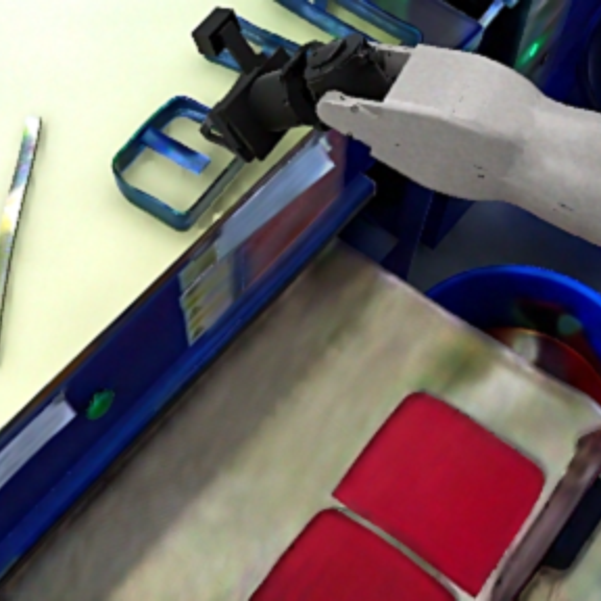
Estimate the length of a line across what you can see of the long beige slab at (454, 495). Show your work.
Actual span: about 22.1 cm
Edges: (373, 438), (515, 538)
Apparent span = sqrt((515 - 373)^2 + (538 - 438)^2) = 174 px
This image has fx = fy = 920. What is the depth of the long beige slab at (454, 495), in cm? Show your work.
Distance = focal length * actual span / apparent span = 920 * 22.1 / 174 = 116.9 cm
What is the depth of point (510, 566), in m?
1.159
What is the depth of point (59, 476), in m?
1.046
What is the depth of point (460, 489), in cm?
120.5
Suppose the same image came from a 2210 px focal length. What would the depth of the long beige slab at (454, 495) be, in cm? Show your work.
Distance = focal length * actual span / apparent span = 2210 * 22.1 / 174 = 280.7 cm
